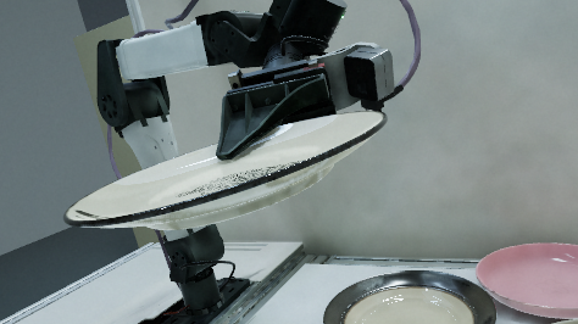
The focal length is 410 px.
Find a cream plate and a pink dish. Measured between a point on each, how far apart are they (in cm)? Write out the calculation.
Cream plate: at (206, 189), depth ≈ 27.0 cm
Pink dish: at (540, 288), depth ≈ 59.2 cm
Difference in the image plane ≈ 43.6 cm
Depth difference = 59.2 - 27.0 = 32.2 cm
Straight-line distance = √(difference in the image plane² + depth difference²) = √(43.6² + 32.2²) = 54.2 cm
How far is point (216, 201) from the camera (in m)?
0.181
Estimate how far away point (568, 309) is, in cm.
49.4
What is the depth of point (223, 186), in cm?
26.2
